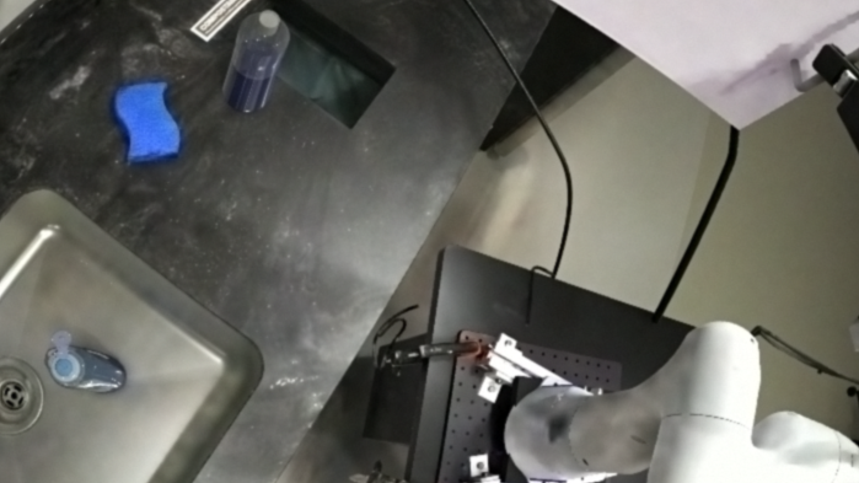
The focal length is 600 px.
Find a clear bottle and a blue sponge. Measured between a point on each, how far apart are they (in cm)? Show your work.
Clear bottle: at (262, 60), depth ~ 70.2 cm
Blue sponge: at (161, 139), depth ~ 75.1 cm
Offset across the image ~ 16.7 cm
Depth offset = 75.1 - 70.2 = 4.9 cm
Straight-line distance = sqrt(offset across the image**2 + depth offset**2) = sqrt(16.7**2 + 4.9**2) = 17.4 cm
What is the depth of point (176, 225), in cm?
74.1
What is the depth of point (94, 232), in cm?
77.0
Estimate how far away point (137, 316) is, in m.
0.82
